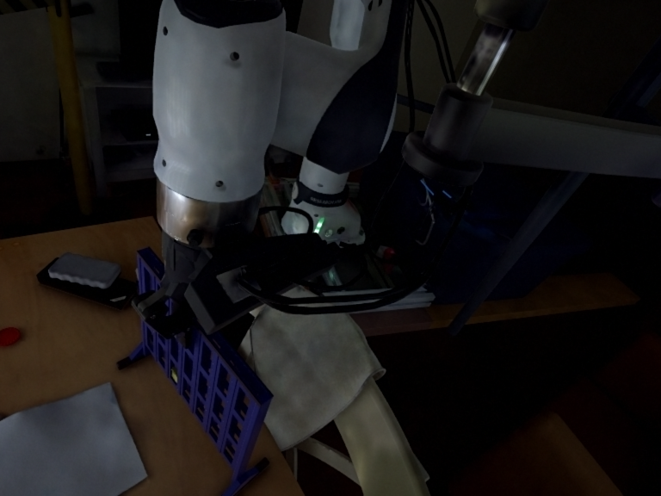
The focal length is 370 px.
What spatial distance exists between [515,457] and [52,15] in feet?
6.21

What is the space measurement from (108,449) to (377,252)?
0.72 meters

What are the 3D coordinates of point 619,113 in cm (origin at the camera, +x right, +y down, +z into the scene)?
(41.1, -19.2, 54.5)

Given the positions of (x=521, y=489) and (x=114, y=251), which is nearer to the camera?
(x=114, y=251)

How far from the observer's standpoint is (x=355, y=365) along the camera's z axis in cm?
50.8

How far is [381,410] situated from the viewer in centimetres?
49.0

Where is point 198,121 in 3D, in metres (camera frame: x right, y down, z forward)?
(-0.084, -0.080, 0.235)

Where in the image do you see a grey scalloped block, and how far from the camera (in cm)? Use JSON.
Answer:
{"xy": [96, 273], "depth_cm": 66.6}

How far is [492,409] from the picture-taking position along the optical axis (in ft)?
5.45

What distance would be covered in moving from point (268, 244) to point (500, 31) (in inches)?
8.94

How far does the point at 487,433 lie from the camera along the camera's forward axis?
1.56 m

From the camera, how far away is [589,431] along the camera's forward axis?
113.9 cm

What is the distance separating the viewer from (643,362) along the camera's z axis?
1198mm

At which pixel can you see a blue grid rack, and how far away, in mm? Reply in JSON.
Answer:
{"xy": [176, 356], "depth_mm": 538}

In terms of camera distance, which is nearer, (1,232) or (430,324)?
(430,324)

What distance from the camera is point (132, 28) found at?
5.522 ft

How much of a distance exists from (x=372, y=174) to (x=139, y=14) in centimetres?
139.5

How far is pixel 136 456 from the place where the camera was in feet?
1.67

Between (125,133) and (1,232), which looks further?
(125,133)
